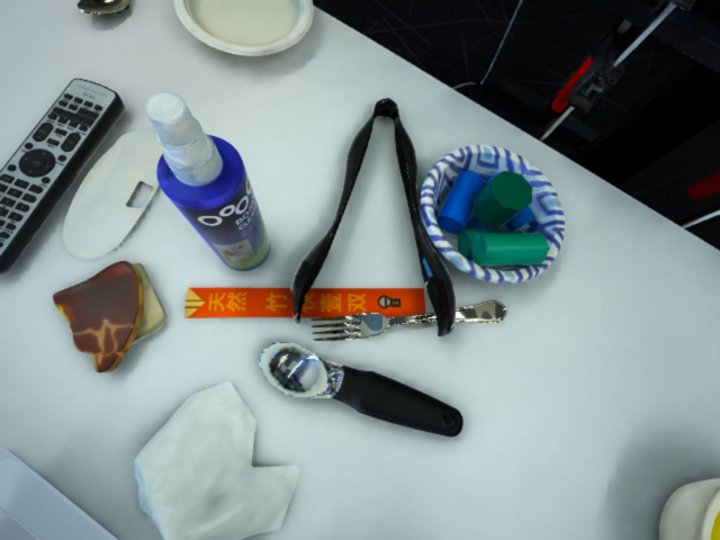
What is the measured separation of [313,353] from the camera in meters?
0.305

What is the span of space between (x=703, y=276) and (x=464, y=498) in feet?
1.211

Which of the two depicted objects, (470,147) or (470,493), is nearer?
(470,493)

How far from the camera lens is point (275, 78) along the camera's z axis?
0.405m

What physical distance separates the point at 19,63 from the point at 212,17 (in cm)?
20.8

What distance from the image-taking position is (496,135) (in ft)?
1.374

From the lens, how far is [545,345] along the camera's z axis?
347 millimetres

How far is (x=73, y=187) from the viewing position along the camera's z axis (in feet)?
1.109

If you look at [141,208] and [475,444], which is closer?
[475,444]

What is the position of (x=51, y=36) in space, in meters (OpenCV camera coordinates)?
(-0.344, -0.260, 0.386)

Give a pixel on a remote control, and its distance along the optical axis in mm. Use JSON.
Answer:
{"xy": [68, 141], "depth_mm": 327}

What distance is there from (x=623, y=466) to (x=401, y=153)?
376mm

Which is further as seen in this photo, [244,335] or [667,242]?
[667,242]

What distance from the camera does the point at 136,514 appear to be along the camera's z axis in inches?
10.52

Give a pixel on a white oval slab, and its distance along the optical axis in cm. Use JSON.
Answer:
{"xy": [100, 196], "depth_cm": 33.7}

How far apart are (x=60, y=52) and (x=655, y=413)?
728 mm

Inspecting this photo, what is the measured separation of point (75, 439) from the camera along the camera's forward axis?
277 millimetres

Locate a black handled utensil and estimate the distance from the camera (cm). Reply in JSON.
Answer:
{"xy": [317, 377], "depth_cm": 29.6}

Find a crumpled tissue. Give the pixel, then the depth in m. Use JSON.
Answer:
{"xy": [219, 476], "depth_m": 0.253}

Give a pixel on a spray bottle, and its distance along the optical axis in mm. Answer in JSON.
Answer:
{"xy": [197, 171], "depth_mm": 190}

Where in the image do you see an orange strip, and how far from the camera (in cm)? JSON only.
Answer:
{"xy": [344, 298], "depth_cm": 33.2}

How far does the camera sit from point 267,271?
0.336 m

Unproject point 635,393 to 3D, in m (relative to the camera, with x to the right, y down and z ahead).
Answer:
(0.273, 0.122, 0.344)
